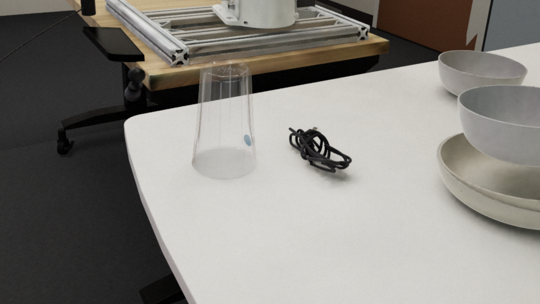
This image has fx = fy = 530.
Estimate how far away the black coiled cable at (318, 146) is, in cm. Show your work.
Real size ≈ 4.3 cm
Opposite edges: (306, 160), (326, 138)
Apparent size = √((326 - 306)² + (160 - 138)²) = 30 px
Distance = focal length · real size / apparent size = 530 · 4.3 / 30 = 76.0 cm
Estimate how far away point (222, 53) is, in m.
1.080
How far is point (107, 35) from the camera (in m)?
1.161
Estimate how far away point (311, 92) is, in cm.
104.4
